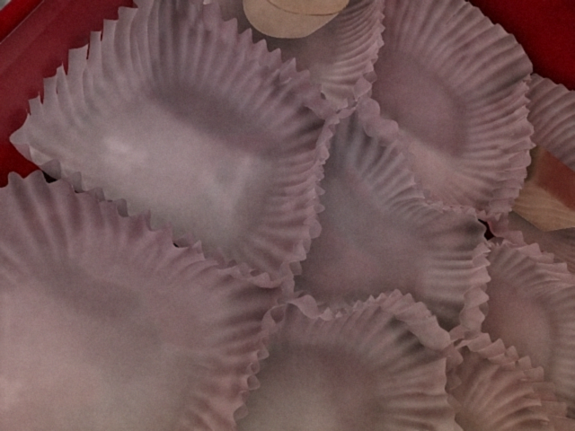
Query: How far is the paper cup @ (234, 178) from me, looking through this camera (mm)?
Result: Approximately 118 mm
Query: At what distance from the camera does the spot at (50, 347) appear (mm)?
Result: Approximately 90 mm
Query: What's the camera's distance to the spot at (318, 66) (mm)?
Result: Approximately 139 mm
Query: Need to know if the spot at (114, 197) is further from the camera than the spot at (39, 109).
Result: Yes
Query: Camera distance of the spot at (542, 168) (mm)?
Result: Approximately 144 mm
Query: Who is nearer to the camera, the spot at (448, 115) or the spot at (437, 231)?
Result: The spot at (437, 231)
Query: How far would I have to move to get from the spot at (114, 197) to the paper cup @ (234, 178) in a straight line (mm)?
Result: Approximately 32 mm
